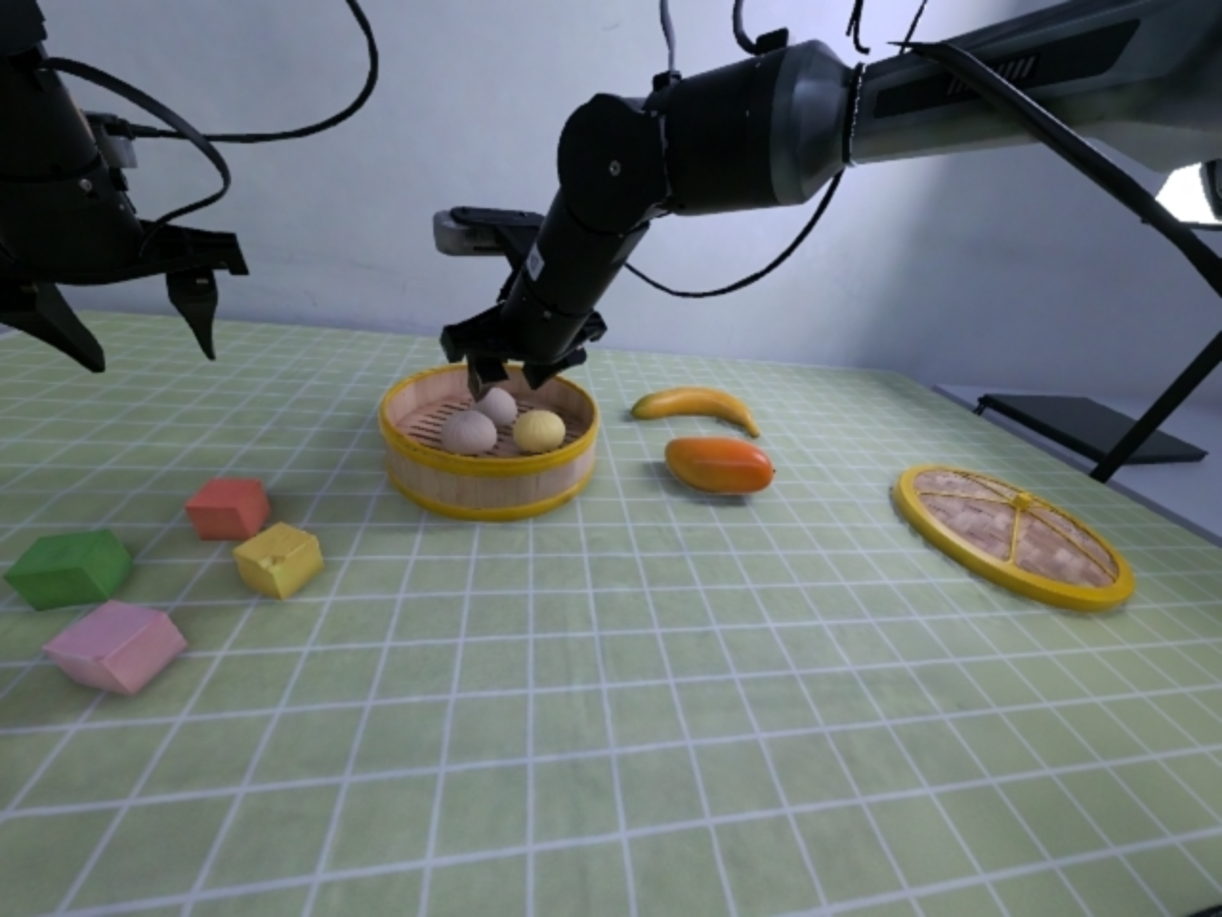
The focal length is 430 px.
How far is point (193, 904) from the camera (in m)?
0.184
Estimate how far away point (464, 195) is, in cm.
66.2
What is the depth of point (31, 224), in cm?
21.5
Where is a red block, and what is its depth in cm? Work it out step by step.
Location: (214, 516)
Opposite edges: (227, 477), (227, 540)
Apparent span = 540 - 477 = 63 px
Actual span ≈ 5.0 cm
Depth = focal length * actual span / apparent span = 430 * 5.0 / 63 = 34.1 cm
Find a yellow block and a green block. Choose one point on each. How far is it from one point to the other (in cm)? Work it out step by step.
Yellow block: pixel (262, 562), depth ≈ 29.0 cm
Green block: pixel (46, 585), depth ≈ 26.9 cm
Difference in the image plane ≈ 11.7 cm
Depth difference = 29.0 - 26.9 = 2.1 cm
Total distance = sqrt(difference in the image plane^2 + depth difference^2) = sqrt(11.7^2 + 2.1^2) = 11.9 cm
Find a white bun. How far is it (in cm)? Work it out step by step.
Location: (476, 432)
Opposite edges: (441, 432), (495, 432)
Apparent span = 495 - 441 = 54 px
Actual span ≈ 5.1 cm
Depth = focal length * actual span / apparent span = 430 * 5.1 / 54 = 40.6 cm
